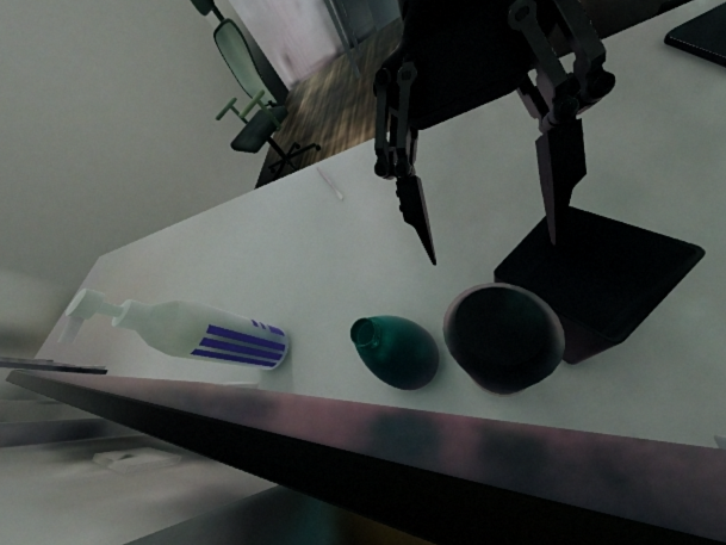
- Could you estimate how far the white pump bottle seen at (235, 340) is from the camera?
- 12.6 in
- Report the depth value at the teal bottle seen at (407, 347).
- 8.8 in
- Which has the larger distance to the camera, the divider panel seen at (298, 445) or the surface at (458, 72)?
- the surface at (458, 72)
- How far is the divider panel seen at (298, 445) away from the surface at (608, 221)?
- 10.0 in
